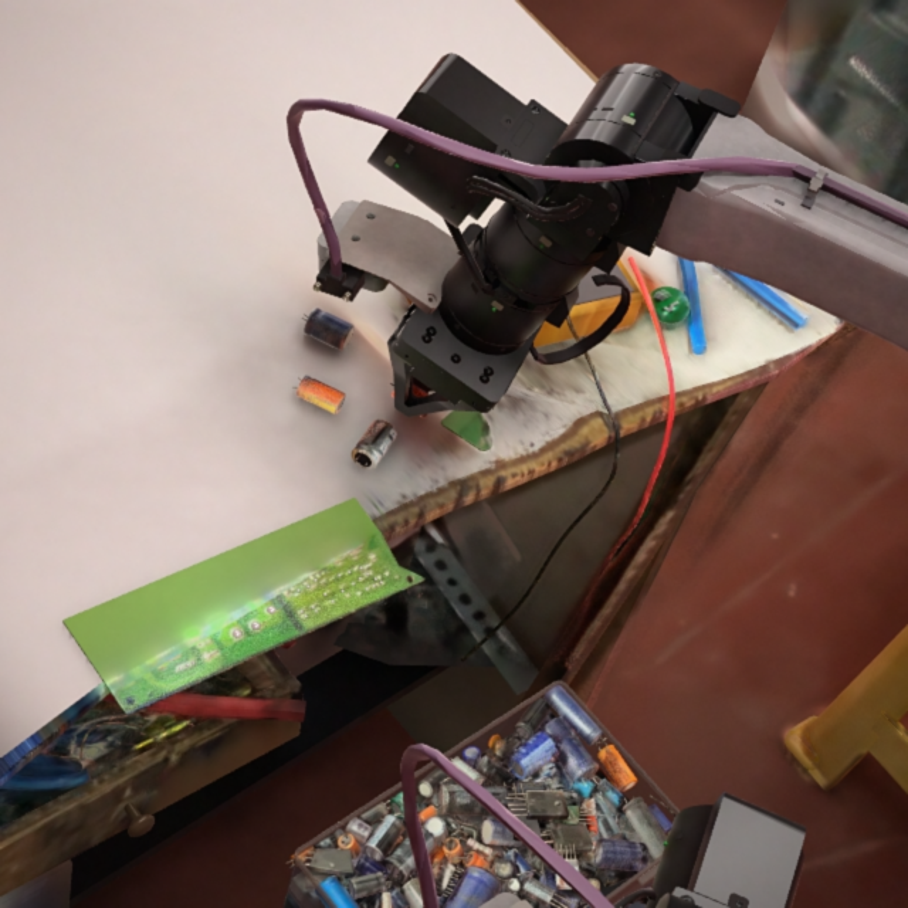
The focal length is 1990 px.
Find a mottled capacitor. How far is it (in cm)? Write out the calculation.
Location: (372, 439)
Endpoints: (358, 466), (389, 423)
Size in the image = sqrt((389 - 358)^2 + (466 - 423)^2) = 53 px
Actual size ≈ 3.1 cm
Distance = focal length * actual size / size in the image = 1990 * 3.1 / 53 = 116.4 cm
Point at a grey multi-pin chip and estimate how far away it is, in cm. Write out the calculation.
Location: (554, 809)
Endpoints: (507, 805), (567, 805)
Size in the image = 567 - 507 = 60 px
Actual size ≈ 3.3 cm
Distance = focal length * actual size / size in the image = 1990 * 3.3 / 60 = 109.5 cm
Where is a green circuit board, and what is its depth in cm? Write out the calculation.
Location: (254, 582)
Endpoints: (94, 668), (382, 537)
Size in the image = sqrt((382 - 94)^2 + (668 - 537)^2) = 316 px
Actual size ≈ 17.9 cm
Distance = focal length * actual size / size in the image = 1990 * 17.9 / 316 = 112.7 cm
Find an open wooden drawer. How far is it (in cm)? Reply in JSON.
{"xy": [107, 800], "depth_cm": 116.2}
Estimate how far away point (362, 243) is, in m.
1.09
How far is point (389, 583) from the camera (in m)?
1.10
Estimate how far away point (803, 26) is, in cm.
240.8
